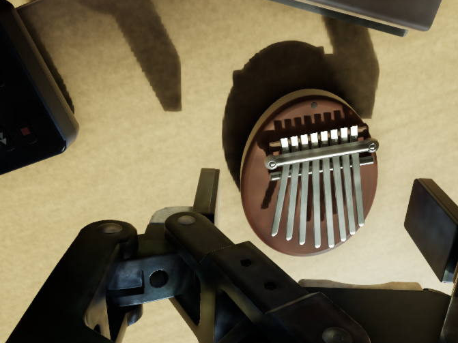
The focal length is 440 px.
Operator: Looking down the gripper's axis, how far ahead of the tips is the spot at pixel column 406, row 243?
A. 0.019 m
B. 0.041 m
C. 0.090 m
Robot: A.
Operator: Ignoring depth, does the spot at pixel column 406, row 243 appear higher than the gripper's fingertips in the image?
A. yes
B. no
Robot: B.
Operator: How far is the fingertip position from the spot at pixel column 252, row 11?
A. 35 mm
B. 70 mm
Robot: B.
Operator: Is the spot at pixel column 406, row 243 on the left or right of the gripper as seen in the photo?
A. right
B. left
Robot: A.
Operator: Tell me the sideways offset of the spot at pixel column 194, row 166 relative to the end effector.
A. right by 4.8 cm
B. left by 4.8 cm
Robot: B.
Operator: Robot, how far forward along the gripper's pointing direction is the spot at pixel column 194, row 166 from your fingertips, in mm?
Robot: 19 mm
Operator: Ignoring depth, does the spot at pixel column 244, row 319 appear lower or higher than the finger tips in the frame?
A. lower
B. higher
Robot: A.
